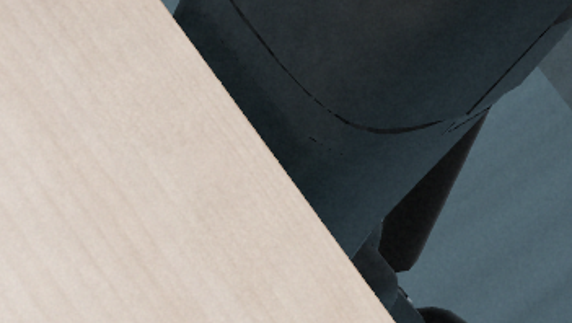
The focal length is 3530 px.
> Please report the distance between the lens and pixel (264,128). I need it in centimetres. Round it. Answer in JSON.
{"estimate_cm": 102}
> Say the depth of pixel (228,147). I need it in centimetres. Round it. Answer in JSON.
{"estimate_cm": 91}
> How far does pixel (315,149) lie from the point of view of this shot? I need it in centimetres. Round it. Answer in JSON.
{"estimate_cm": 101}
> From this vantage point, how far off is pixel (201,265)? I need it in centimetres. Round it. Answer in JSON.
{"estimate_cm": 90}
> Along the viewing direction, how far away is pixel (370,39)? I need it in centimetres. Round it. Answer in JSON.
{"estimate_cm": 98}
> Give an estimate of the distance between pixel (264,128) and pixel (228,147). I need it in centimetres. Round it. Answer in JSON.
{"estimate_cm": 11}
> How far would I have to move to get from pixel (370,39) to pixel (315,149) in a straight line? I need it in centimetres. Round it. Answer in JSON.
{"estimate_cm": 5}
